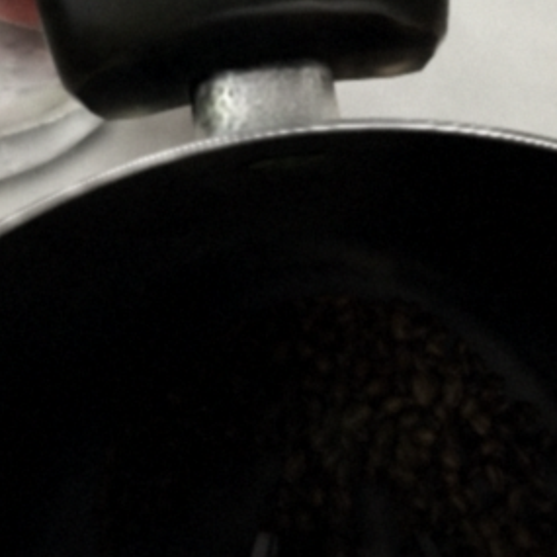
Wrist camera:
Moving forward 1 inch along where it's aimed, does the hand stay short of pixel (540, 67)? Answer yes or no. no
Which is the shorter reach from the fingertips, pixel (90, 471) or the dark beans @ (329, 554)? dark beans @ (329, 554)
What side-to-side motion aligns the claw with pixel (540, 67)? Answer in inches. right: 4.0
